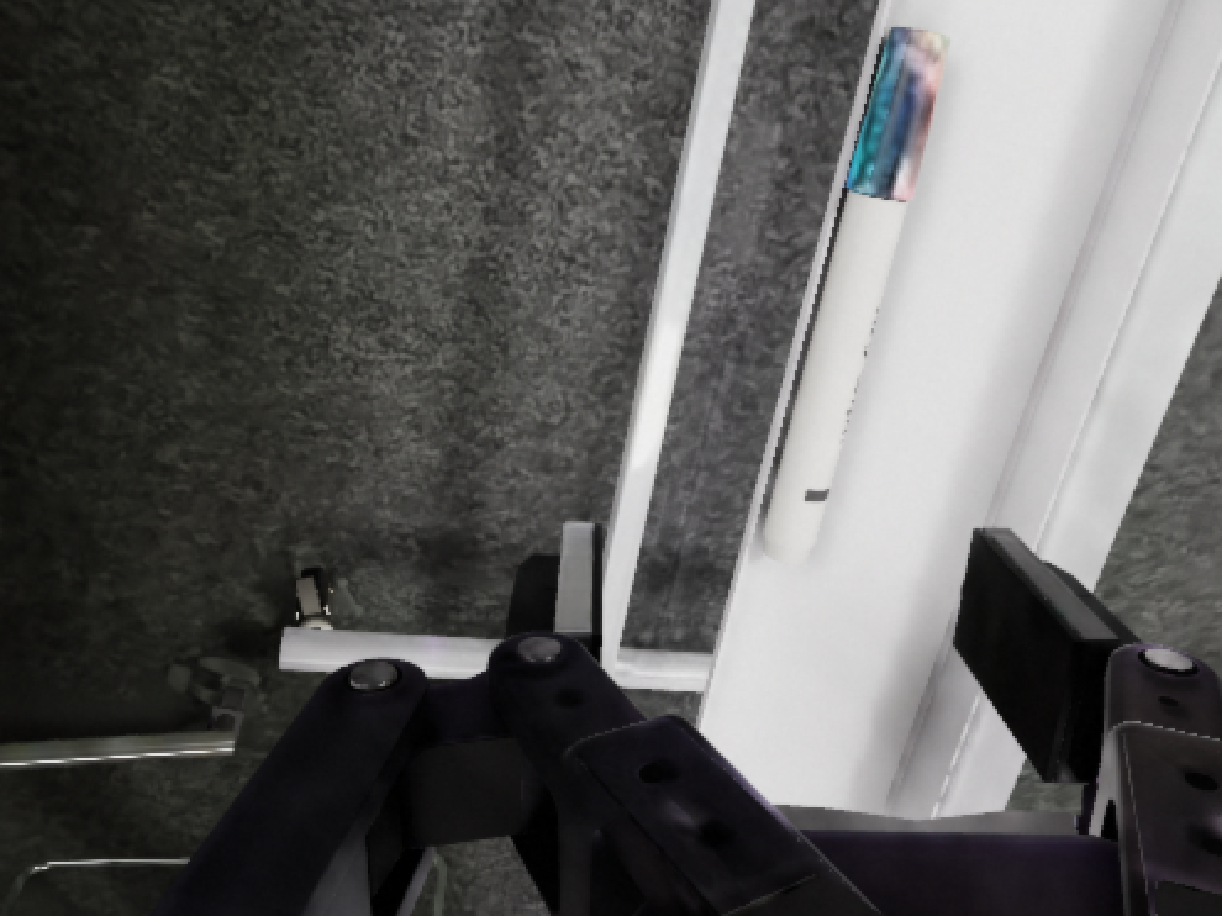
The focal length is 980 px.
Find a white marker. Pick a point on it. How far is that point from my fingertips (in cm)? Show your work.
Where the fingertips would meet: pixel (779, 570), depth ≈ 16.8 cm
White marker: pixel (850, 327), depth ≈ 24.3 cm
Ahead = object depth − fingertip depth = 24.3 − 16.8 = 7.5 cm
Right of the fingertips ≈ 2.9 cm
Down from the fingertips ≈ -5.2 cm
Total distance = √(ahead² + right² + down²) = √(7.5² + 2.9² + (-5.2)²) = 9.6 cm
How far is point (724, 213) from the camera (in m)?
0.913
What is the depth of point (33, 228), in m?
0.822
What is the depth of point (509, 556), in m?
1.015
